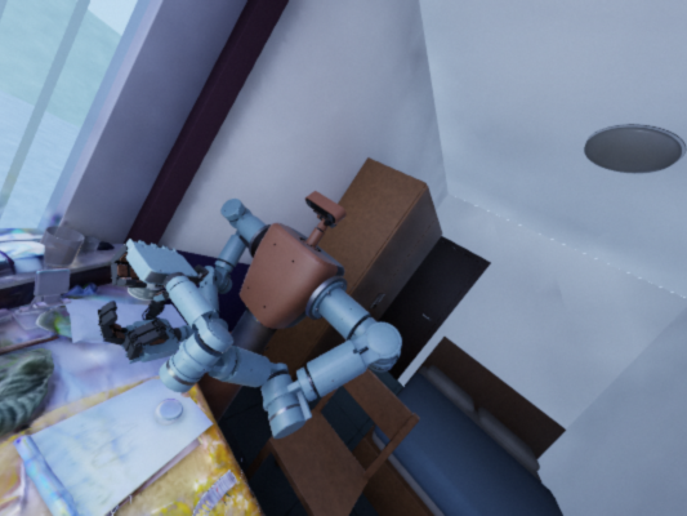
<question>distance from camera to the flat rectangular sheet at (90, 443)?</question>
<answer>45.9 centimeters</answer>
<question>Tell me the distance from the viewpoint to the point at (178, 338).</question>
<answer>63.9 centimeters</answer>
<question>Estimate how far from the lens the point at (362, 279) is.</question>
<answer>168.7 centimeters</answer>
